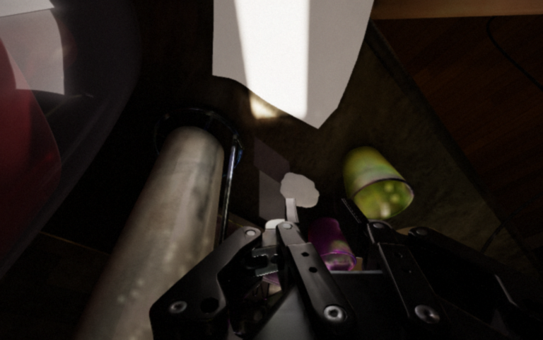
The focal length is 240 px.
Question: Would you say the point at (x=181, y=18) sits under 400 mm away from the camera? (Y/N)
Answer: Y.

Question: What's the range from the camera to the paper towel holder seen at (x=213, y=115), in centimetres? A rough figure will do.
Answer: About 31 cm.

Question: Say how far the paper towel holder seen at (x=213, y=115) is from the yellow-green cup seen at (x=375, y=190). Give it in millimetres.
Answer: About 259 mm.

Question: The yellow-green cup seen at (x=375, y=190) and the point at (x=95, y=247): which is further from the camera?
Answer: The point at (x=95, y=247).

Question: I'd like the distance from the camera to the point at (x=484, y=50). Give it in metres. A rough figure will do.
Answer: About 1.15 m.

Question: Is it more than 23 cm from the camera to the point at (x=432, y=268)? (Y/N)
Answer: N.

